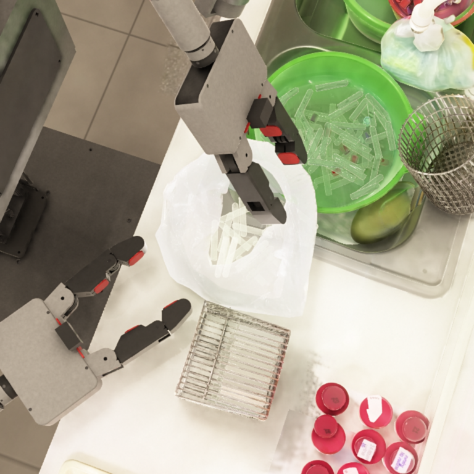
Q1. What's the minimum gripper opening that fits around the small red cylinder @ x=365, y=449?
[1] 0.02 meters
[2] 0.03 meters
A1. [2] 0.03 meters

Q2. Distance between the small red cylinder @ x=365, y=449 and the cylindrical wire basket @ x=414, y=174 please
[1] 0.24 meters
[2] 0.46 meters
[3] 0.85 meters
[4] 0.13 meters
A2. [2] 0.46 meters

